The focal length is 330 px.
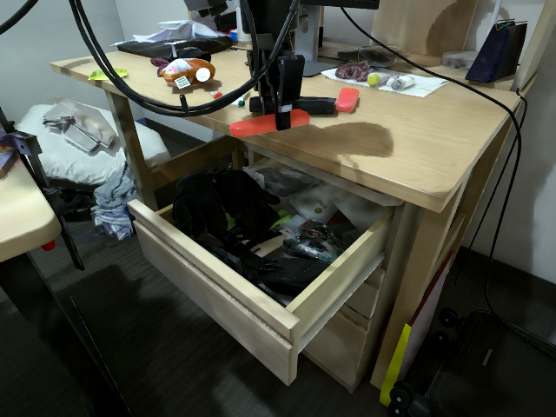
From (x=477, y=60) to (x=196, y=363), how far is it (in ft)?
3.721

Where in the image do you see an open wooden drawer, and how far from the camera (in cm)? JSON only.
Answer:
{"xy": [182, 262], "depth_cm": 52.6}

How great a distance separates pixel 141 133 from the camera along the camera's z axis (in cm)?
167.8

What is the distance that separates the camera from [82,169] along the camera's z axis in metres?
1.542

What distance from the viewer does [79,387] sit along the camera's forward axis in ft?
2.345

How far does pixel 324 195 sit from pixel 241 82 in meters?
0.373

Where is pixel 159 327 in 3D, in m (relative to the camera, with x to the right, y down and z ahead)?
(-0.410, 0.410, 1.136)

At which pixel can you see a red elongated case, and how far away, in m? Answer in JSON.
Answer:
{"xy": [248, 127], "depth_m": 0.462}

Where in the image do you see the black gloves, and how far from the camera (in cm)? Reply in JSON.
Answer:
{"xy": [243, 194], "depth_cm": 64.3}

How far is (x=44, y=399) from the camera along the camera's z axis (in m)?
0.947

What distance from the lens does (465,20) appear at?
949 millimetres

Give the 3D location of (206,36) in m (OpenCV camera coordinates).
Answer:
(-0.256, -0.612, 1.172)

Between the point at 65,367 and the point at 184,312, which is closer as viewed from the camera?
the point at 65,367

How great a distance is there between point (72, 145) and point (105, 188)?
0.286 metres

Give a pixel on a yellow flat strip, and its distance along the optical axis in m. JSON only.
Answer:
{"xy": [399, 366], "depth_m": 0.808}

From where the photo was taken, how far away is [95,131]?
153.8cm

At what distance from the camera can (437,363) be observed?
3.359ft

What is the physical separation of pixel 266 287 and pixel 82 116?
4.768 feet

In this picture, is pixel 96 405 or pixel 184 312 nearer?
pixel 96 405

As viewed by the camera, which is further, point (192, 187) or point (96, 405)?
point (96, 405)

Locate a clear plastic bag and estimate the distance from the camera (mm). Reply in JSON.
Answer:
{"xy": [298, 246], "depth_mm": 590}

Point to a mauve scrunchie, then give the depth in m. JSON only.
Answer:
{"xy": [353, 71], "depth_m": 0.837}

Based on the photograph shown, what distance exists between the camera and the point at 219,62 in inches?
40.86
